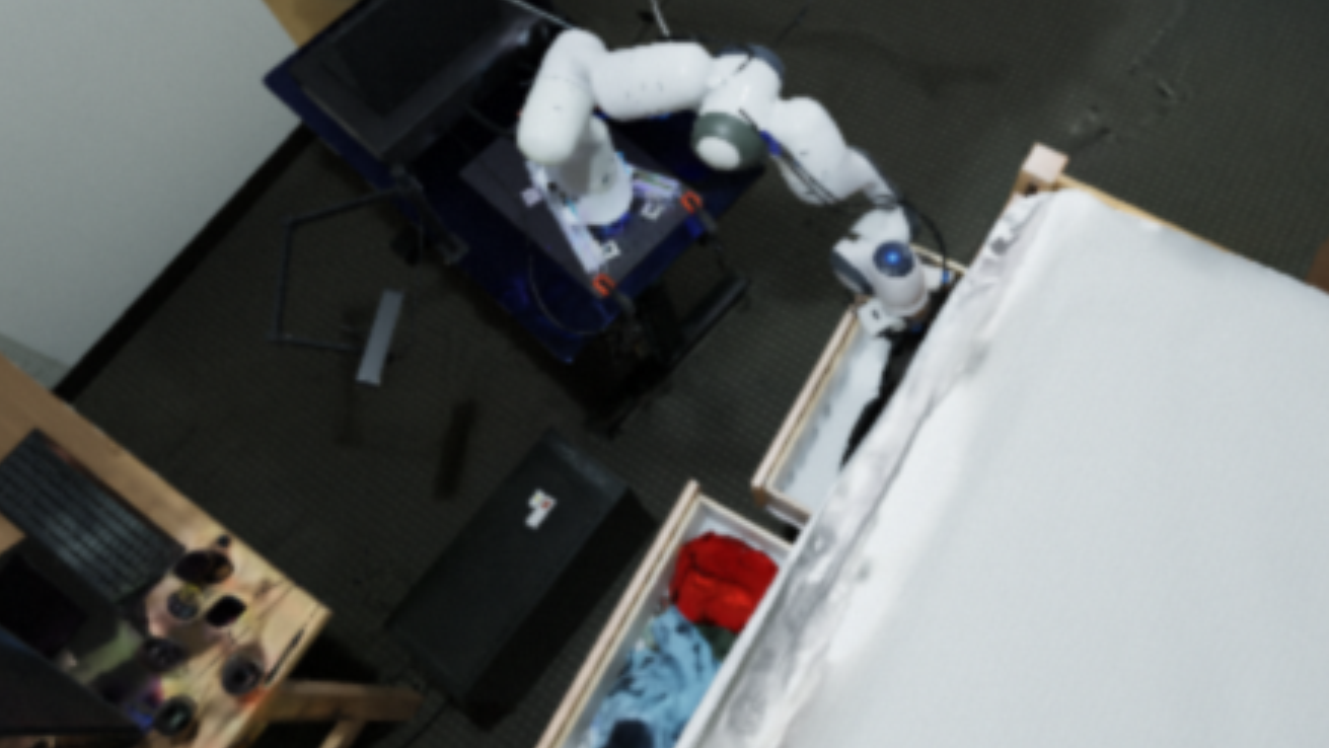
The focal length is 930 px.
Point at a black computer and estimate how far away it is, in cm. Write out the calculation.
Position in the image: (488, 573)
Opposite edges: (438, 679), (611, 471)
Apparent size = sqrt((611 - 438)**2 + (679 - 471)**2) = 271 px
Real size ~ 53.5 cm
Depth = focal length * real size / apparent size = 930 * 53.5 / 271 = 183.6 cm
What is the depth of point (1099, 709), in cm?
111.6
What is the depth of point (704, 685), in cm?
163.4
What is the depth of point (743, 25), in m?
3.074
